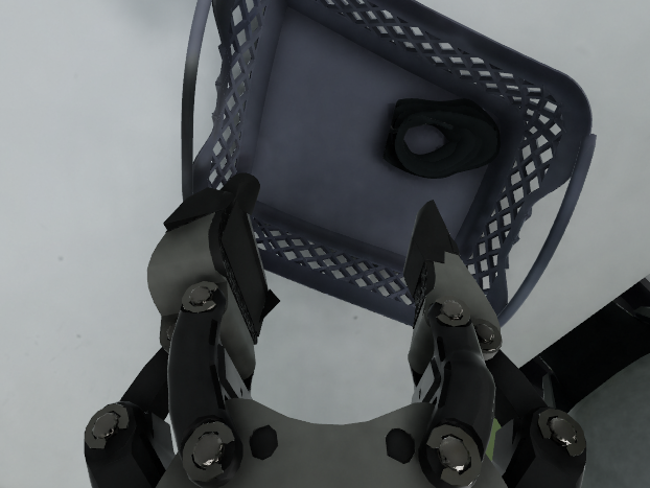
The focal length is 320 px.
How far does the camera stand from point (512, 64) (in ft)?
0.499

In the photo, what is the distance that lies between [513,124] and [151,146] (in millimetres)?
249

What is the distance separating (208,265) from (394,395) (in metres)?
0.277

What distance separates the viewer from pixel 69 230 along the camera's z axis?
0.875 feet

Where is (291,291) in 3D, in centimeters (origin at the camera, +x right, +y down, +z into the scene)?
(-2.9, 4.0, 27.3)

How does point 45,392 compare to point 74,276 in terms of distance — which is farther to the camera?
point 45,392

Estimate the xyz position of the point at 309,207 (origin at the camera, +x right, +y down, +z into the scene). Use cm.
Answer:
(-1.2, -2.7, 24.3)

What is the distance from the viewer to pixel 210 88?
22.1 cm

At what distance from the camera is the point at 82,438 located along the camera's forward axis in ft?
1.171

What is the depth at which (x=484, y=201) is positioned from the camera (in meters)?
0.221

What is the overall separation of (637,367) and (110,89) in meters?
0.473

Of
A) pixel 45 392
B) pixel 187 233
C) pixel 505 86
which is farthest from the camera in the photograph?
pixel 45 392

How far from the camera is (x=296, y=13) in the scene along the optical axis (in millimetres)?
200

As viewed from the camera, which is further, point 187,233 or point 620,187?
point 620,187

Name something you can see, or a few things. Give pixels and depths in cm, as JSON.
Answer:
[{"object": "coiled black flat lace", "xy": [472, 132], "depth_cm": 20.5}, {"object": "dark plastic basket", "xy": [306, 182], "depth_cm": 23.6}]

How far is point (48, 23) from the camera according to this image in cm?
21.3

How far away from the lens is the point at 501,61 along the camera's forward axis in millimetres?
153

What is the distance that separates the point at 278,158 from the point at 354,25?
94 mm
